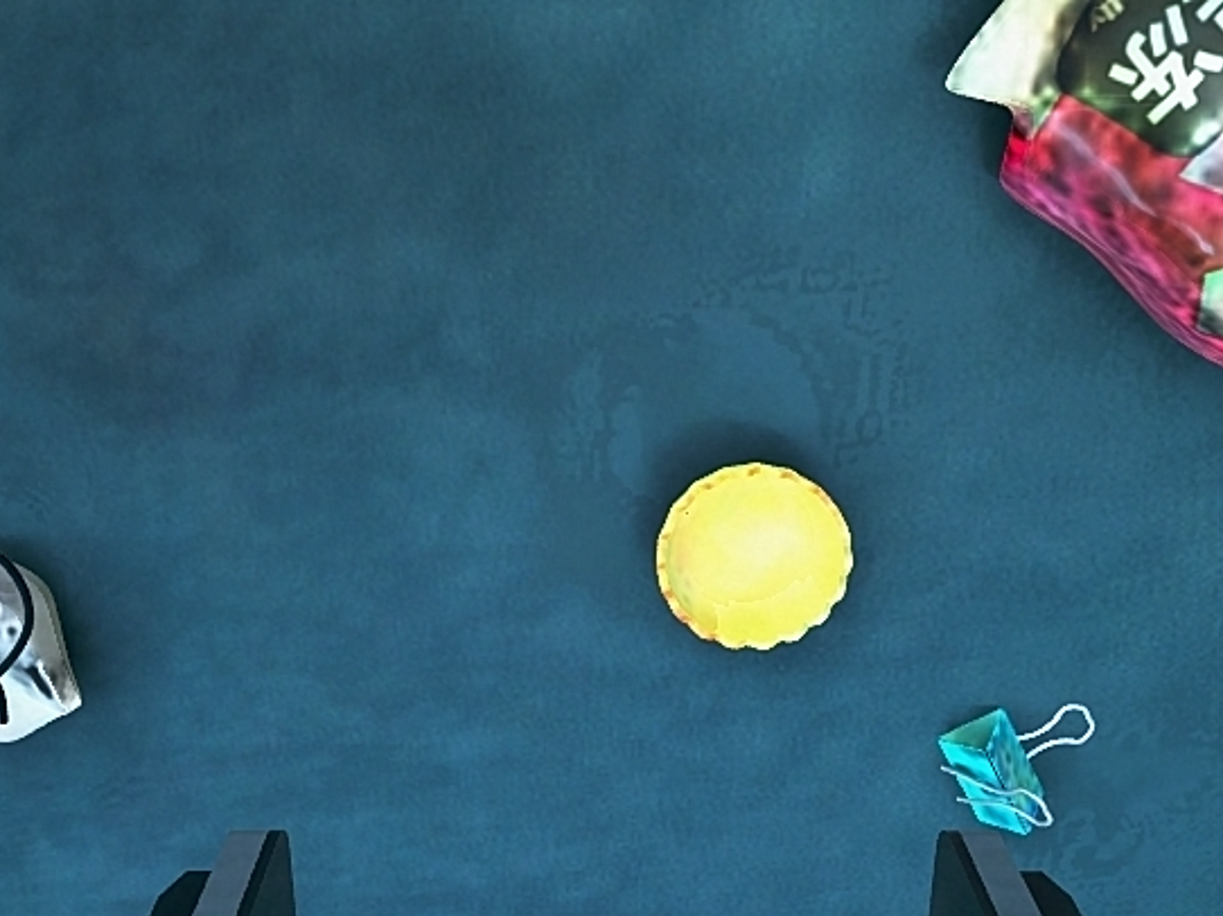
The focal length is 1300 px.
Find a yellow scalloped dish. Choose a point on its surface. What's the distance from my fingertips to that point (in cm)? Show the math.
Where the fingertips would meet: pixel (611, 859), depth ≈ 17.9 cm
Yellow scalloped dish: pixel (759, 580), depth ≈ 32.1 cm
Ahead = object depth - fingertip depth = 32.1 - 17.9 = 14.2 cm
Right of the fingertips ≈ 4.0 cm
Down from the fingertips ≈ -2.8 cm
Total distance = √(ahead² + right² + down²) = √(14.2² + 4.0² + (-2.8)²) = 15.0 cm
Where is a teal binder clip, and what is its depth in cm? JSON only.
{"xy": [982, 752], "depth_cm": 32.7}
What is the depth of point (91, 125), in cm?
28.8
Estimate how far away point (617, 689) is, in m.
0.34
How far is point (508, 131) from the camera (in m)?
0.29
